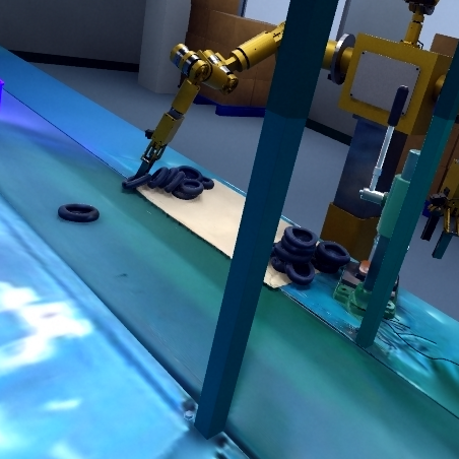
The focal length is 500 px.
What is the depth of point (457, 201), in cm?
114.7
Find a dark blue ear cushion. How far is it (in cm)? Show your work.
Position in the image: (186, 184)
Edge pixels: (177, 187), (204, 187)
Apparent size = 204 - 177 = 27 px
Real size: about 8.3 cm
Depth = focal length * real size / apparent size = 500 * 8.3 / 27 = 153.7 cm
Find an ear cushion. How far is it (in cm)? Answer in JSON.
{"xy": [305, 274], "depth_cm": 127.6}
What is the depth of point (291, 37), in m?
0.529
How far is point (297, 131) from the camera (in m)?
0.574
